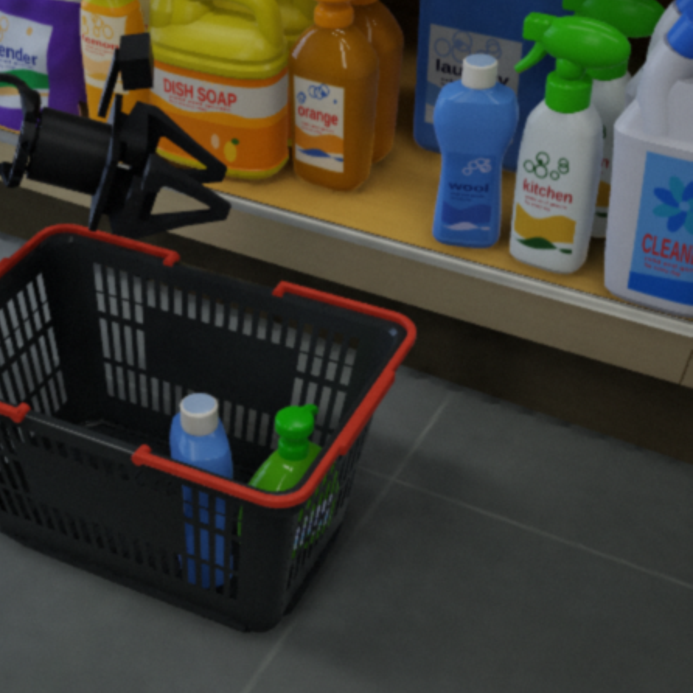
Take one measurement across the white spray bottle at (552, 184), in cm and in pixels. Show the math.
True size ≈ 7.1 cm
Edges: (516, 180), (598, 191)
Apparent size = √((598 − 516)² + (191 − 180)²) = 83 px
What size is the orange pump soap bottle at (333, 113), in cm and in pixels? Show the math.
True size ≈ 16.2 cm
Edges: (333, 29), (333, 189)
Apparent size = 189 − 29 = 160 px
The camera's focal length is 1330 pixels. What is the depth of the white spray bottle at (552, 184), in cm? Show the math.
Depth = focal length × true size ÷ apparent size = 1330 × 7.1 ÷ 83 = 113.8 cm
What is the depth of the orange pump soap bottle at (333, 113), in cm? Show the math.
Depth = focal length × true size ÷ apparent size = 1330 × 16.2 ÷ 160 = 134.7 cm
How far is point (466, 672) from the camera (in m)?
1.053
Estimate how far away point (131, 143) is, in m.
1.002
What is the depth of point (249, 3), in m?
1.264
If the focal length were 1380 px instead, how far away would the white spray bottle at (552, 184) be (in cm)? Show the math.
Depth = focal length × true size ÷ apparent size = 1380 × 7.1 ÷ 83 = 118.0 cm
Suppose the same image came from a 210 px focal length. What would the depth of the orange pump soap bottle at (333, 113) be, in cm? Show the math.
Depth = focal length × true size ÷ apparent size = 210 × 16.2 ÷ 160 = 21.3 cm
